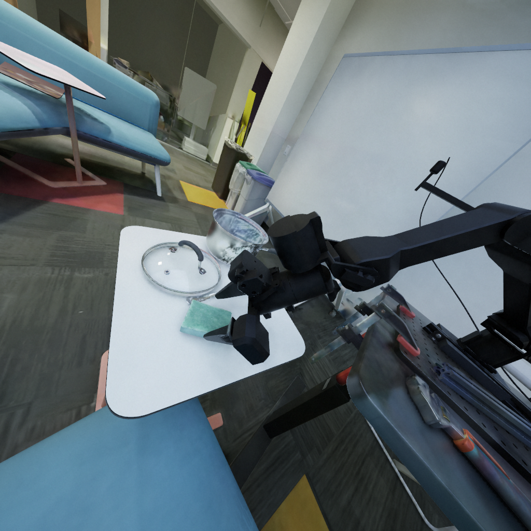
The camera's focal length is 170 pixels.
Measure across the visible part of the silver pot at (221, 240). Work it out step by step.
Actual size ~ 18.7 cm
Edges: (205, 240), (263, 228)
Size in the image = sqrt((263 - 205)**2 + (240 - 228)**2) = 59 px
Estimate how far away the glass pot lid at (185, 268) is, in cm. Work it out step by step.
Actual size ~ 16.0 cm
Edges: (143, 274), (218, 264)
Size in the image = sqrt((218 - 143)**2 + (274 - 264)**2) = 76 px
Distance from the camera = focal length * actual size / size in the image = 170 * 16.0 / 76 = 35.8 cm
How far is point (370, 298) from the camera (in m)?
1.694
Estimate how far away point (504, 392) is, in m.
0.352
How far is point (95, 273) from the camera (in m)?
0.906
